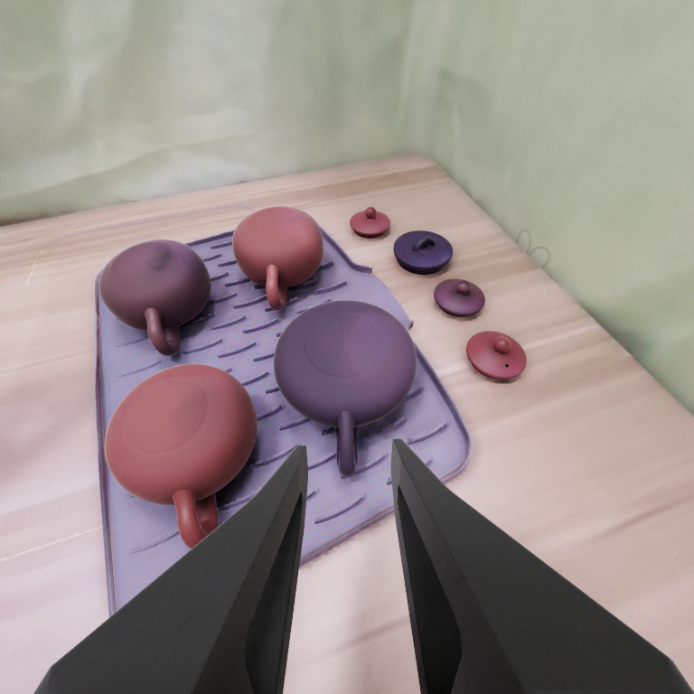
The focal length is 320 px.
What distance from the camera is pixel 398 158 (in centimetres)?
47.0

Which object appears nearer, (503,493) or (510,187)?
(503,493)

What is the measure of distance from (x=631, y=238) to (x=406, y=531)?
0.285 metres

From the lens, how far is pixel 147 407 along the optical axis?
0.179 meters

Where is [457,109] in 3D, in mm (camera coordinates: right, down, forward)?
(134, -287, 392)

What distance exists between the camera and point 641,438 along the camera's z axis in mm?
224

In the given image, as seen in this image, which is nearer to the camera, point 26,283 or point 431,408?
point 431,408

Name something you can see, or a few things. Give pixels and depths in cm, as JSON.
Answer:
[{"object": "purplish maroon teapot lid", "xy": [457, 302], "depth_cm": 28.4}, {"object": "dark purple teapot lid", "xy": [420, 258], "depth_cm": 31.7}, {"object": "red teapot lid", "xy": [486, 353], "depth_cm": 25.1}]

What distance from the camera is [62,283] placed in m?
0.324

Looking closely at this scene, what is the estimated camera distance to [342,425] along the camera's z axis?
0.607ft

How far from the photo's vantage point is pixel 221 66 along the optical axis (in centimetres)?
35.2

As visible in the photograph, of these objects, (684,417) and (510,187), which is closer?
(684,417)

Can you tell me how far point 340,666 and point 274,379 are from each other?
16.9cm

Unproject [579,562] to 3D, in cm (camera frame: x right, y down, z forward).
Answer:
(13.1, 12.2, 18.3)

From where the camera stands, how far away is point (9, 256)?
35.1 centimetres

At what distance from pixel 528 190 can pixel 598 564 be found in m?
0.316

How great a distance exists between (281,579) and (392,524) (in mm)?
126

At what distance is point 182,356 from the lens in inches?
10.41
